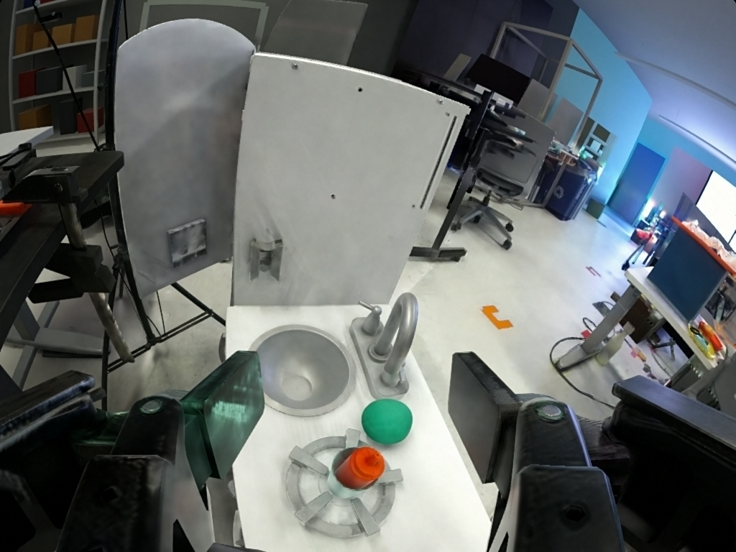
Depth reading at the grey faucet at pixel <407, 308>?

35.7 centimeters

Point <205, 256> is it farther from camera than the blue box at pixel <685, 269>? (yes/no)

no

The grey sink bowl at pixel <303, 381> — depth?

49.2 centimeters

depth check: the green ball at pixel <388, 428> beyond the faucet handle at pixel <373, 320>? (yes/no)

no

